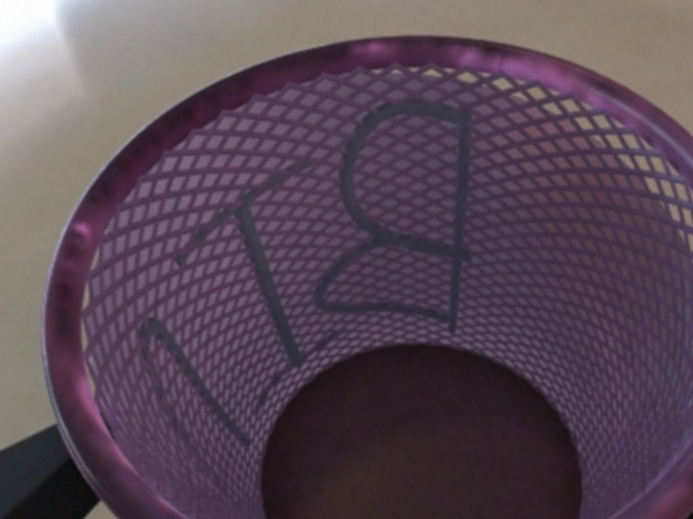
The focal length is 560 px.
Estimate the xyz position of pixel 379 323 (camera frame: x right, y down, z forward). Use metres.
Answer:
(0.009, 0.018, 0.152)

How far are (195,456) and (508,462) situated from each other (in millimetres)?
81

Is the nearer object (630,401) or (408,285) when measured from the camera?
(630,401)

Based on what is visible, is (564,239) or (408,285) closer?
(564,239)

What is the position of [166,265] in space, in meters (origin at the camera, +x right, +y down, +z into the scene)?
(-0.031, 0.001, 0.093)

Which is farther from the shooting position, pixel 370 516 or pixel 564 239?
pixel 370 516

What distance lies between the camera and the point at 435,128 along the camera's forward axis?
0.343ft

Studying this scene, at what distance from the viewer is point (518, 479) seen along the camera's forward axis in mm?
130

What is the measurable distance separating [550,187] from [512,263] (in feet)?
0.085

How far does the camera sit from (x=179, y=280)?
0.313 feet

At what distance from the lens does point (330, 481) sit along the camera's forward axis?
13.6 cm

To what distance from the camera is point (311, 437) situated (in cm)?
14.4

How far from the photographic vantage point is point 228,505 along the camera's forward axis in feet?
0.318

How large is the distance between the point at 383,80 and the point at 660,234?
55 millimetres

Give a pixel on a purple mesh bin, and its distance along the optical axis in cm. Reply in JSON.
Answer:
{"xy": [445, 414], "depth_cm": 14.5}

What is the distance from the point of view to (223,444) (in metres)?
0.114

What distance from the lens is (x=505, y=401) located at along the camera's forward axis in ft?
0.475

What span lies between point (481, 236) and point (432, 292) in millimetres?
26
